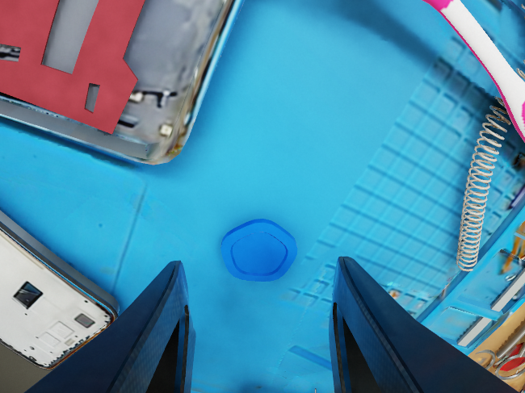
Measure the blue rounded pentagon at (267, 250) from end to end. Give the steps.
Physical size ≈ 2.6 cm
Edges: (221, 250), (297, 250)
Apparent size = 297 - 221 = 76 px
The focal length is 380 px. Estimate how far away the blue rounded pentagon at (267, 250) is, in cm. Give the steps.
Depth = focal length · physical size / apparent size = 380 · 2.6 / 76 = 13.0 cm
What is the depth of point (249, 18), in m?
0.09
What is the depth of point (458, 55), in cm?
9.5
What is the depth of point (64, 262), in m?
0.13
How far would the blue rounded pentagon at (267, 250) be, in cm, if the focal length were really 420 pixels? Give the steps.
Depth = focal length · physical size / apparent size = 420 · 2.6 / 76 = 14.4 cm
